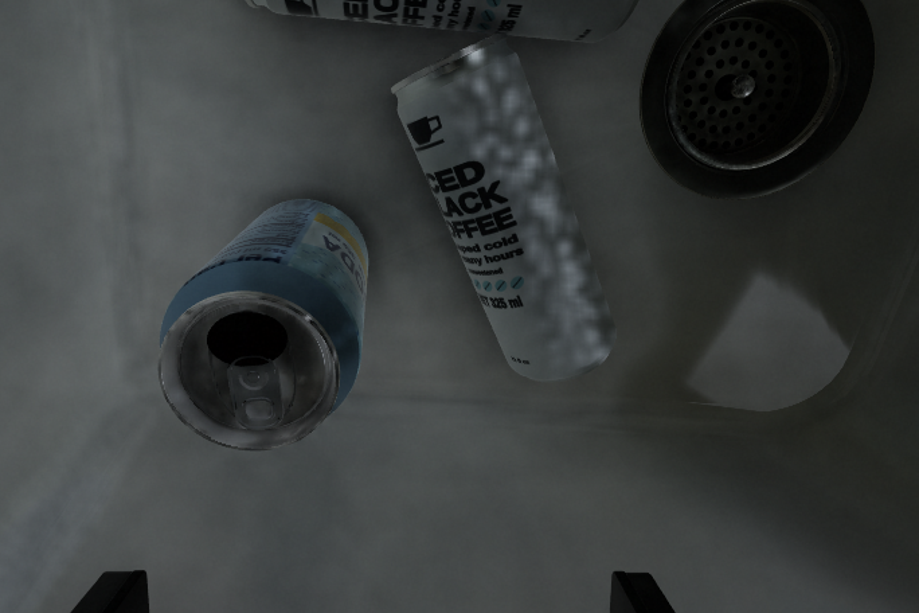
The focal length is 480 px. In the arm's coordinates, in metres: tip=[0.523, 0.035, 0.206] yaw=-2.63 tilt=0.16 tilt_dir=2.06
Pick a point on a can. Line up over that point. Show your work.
Can: at (535, 280)
Going straight down, the gripper lands at: (393, 284)
Error right in the picture: about 0.062 m
Error up in the picture: about 0.023 m
Picture right, in the arm's axes = (cos(yaw), sin(yaw)) = (cos(-2.63), sin(-2.63)) = (-0.872, -0.490)
Picture up, in the arm's axes = (-sin(yaw), cos(yaw)) = (0.490, -0.872)
Move = error right * picture right + error up * picture up = 0.062 * (-0.872, -0.490) + 0.023 * (0.490, -0.872) = (-0.043, -0.050) m
Goal = tip + move = (0.523, 0.035) + (-0.043, -0.050) = (0.480, -0.015) m
Distance to move = sqrt((-0.043)^2 + (-0.050)^2) = 0.066 m
Lined up before the move (within 0.02 m)? 0.066 >= 0.02, so no
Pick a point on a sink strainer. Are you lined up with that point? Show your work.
Sink strainer: at (763, 45)
Going straight down, the gripper lands at: (393, 284)
Error right in the picture: about 0.200 m
Error up in the picture: about 0.129 m
Picture right, in the arm's axes = (cos(yaw), sin(yaw)) = (cos(-2.63), sin(-2.63)) = (-0.872, -0.490)
Picture up, in the arm's axes = (-sin(yaw), cos(yaw)) = (0.490, -0.872)
Move = error right * picture right + error up * picture up = 0.200 * (-0.872, -0.490) + 0.129 * (0.490, -0.872) = (-0.111, -0.210) m
Goal = tip + move = (0.523, 0.035) + (-0.111, -0.210) = (0.412, -0.175) m
Distance to move = sqrt((-0.111)^2 + (-0.210)^2) = 0.238 m
Lined up (within 0.02 m)? 0.238 >= 0.02, so no
